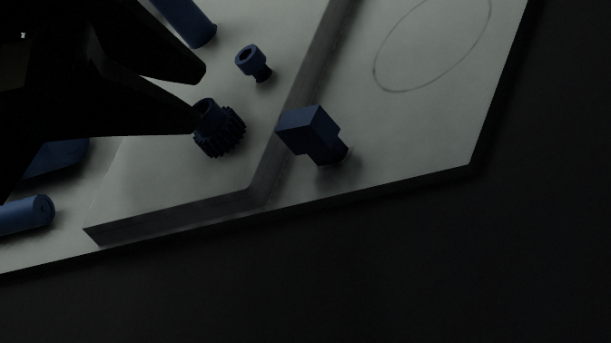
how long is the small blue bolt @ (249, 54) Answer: 1.8 cm
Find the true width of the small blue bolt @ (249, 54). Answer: 1.3 cm
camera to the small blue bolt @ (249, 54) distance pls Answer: 110.7 cm
